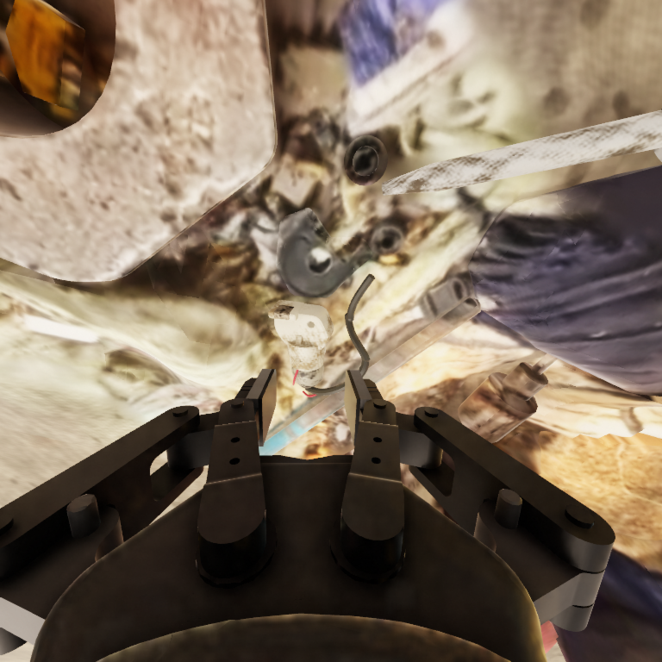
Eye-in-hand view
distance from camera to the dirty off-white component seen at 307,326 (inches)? 8.4 inches
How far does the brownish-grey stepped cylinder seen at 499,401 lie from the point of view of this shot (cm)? 23.8 centimeters
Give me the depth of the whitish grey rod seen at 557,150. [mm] 147 millimeters
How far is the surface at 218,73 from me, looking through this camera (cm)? 11.6 centimeters
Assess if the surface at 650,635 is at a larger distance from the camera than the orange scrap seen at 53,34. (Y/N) Y
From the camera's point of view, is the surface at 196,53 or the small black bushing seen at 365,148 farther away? The small black bushing seen at 365,148
